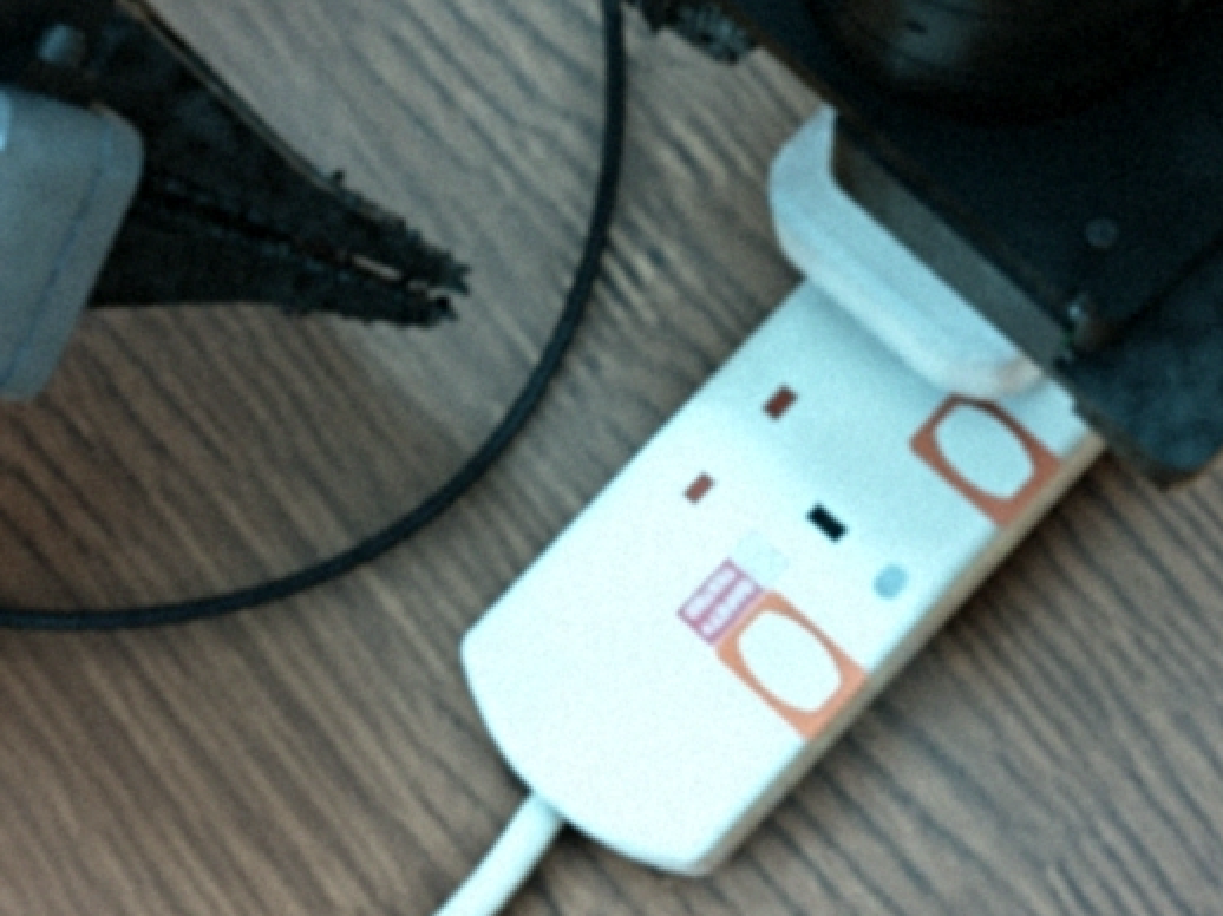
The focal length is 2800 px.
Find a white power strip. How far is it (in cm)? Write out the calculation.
Location: (615, 690)
Edge pixels: (644, 448), (892, 675)
Size in the image = sqrt((892 - 644)^2 + (675 - 448)^2) = 336 px
Real size ≈ 6.3 cm
Depth = focal length * real size / size in the image = 2800 * 6.3 / 336 = 52.5 cm
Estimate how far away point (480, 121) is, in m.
0.578
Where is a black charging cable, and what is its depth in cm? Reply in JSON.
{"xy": [612, 161], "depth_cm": 56.8}
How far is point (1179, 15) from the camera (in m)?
0.379
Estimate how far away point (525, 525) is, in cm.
55.5
